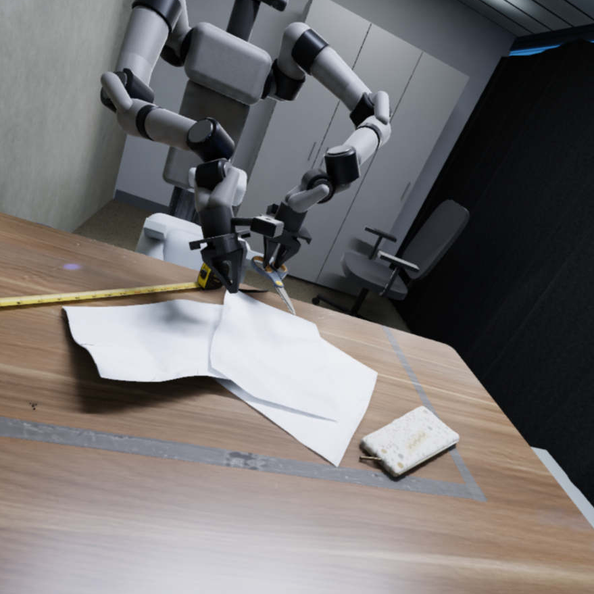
dist the white paper @ (267,358) to the white patterned pen bag @ (423,437)	29 cm
greater camera distance (the spot at pixel (225,453), the spot at pixel (144,315))	the spot at pixel (144,315)
the spot at pixel (444,586)/the white patterned pen bag @ (423,437) closer to camera	the spot at pixel (444,586)
estimated depth of the white paper @ (267,358)	67 cm
dist the spot at pixel (144,315) to the spot at pixel (444,586)	54 cm
the spot at pixel (266,260) distance to camera	78 cm
the spot at pixel (547,526) to the spot at pixel (455,507) straight line	17 cm
distance camera to the spot at pixel (516,524)	58 cm
